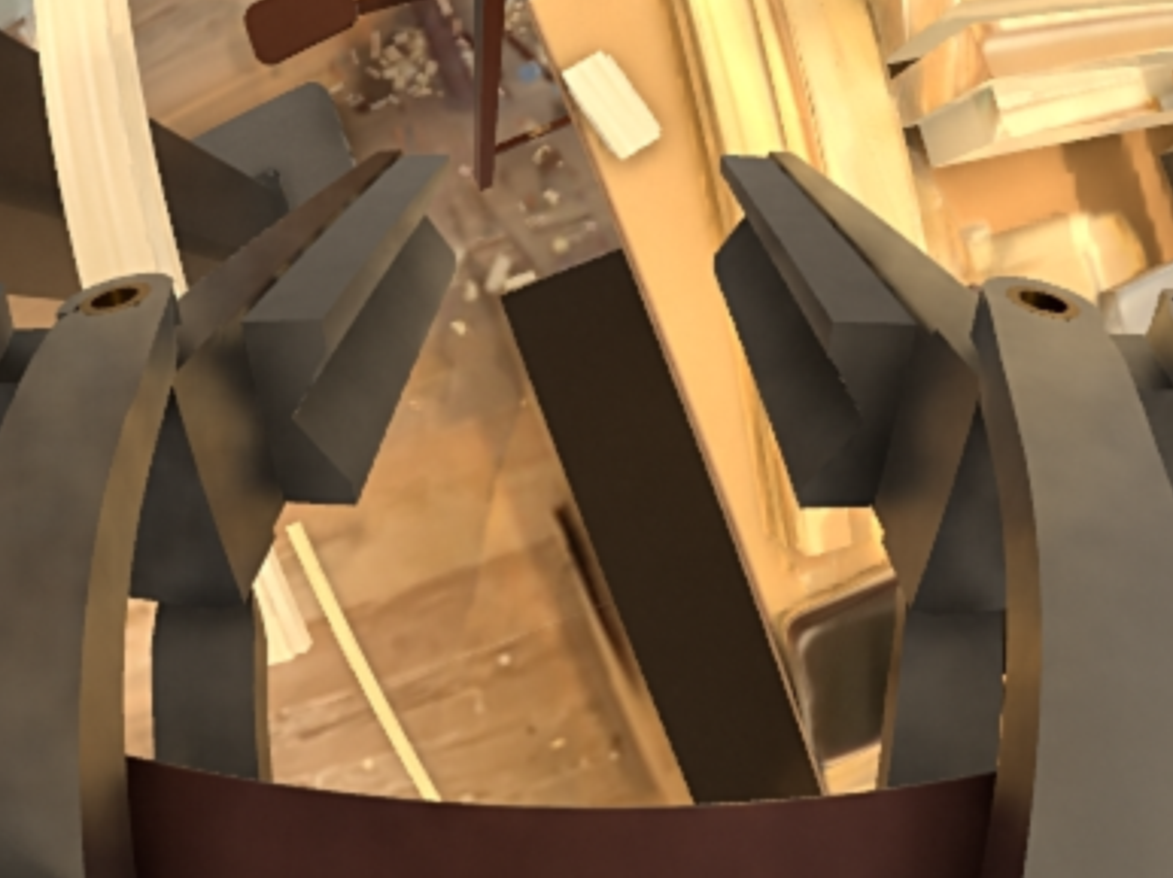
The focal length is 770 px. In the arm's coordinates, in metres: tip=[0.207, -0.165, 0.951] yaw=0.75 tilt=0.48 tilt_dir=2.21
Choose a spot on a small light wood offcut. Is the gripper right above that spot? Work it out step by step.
Small light wood offcut: at (603, 98)
Spot straight below the gripper: (550, 335)
Gap right in the picture ≈ 0.018 m
Gap up in the picture ≈ 0.090 m
Picture right, in the arm's axes = (cos(yaw), sin(yaw)) = (cos(0.75), sin(0.75)) = (0.732, 0.682)
Picture up, in the arm's axes = (-sin(yaw), cos(yaw)) = (-0.682, 0.732)
Move = gap right × picture right + gap up × picture up = 0.018 × (0.732, 0.682) + 0.090 × (-0.682, 0.732) = (-0.048, 0.078) m
Goal = tip + move = (0.207, -0.165) + (-0.048, 0.078) = (0.159, -0.087) m
Length of the move = √((-0.048)² + 0.078²) = 0.092 m
Lined up (within 0.02 m)? 0.092 ≥ 0.02, so no
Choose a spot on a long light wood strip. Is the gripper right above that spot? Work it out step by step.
Long light wood strip: at (126, 217)
Spot straight below the gripper: (550, 335)
Gap right in the picture ≈ -0.104 m
Gap up in the picture ≈ 0.008 m
Picture right, in the arm's axes = (cos(yaw), sin(yaw)) = (cos(0.75), sin(0.75)) = (0.732, 0.682)
Picture up, in the arm's axes = (-sin(yaw), cos(yaw)) = (-0.682, 0.732)
Move = gap right × picture right + gap up × picture up = -0.104 × (0.732, 0.682) + 0.008 × (-0.682, 0.732) = (-0.082, -0.065) m
Goal = tip + move = (0.207, -0.165) + (-0.082, -0.065) = (0.125, -0.230) m
Length of the move = √((-0.082)² + (-0.065)²) = 0.105 m
Lined up (within 0.02 m)? 0.105 ≥ 0.02, so no
